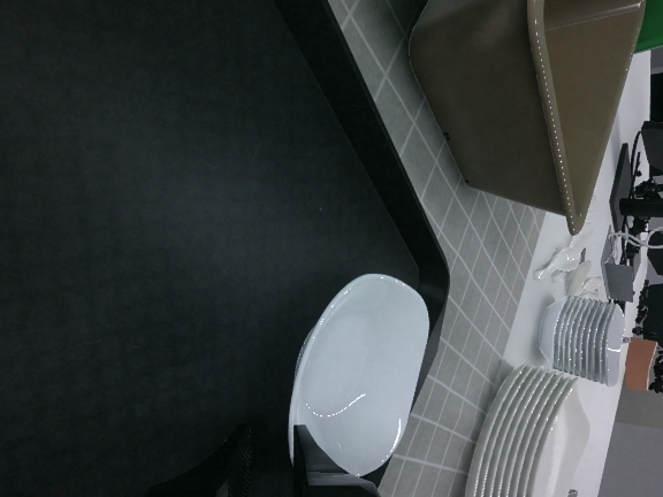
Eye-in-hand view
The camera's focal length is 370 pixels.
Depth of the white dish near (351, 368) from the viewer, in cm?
It's about 25.7 centimeters away.
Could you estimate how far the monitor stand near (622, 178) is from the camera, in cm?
103.1 centimeters.
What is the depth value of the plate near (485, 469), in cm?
Maybe 45.1 centimeters.
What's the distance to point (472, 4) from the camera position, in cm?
Roughly 23.0 centimeters.
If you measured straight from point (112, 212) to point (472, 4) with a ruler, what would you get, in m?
Straight line: 0.231 meters.
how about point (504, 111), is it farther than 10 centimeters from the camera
yes
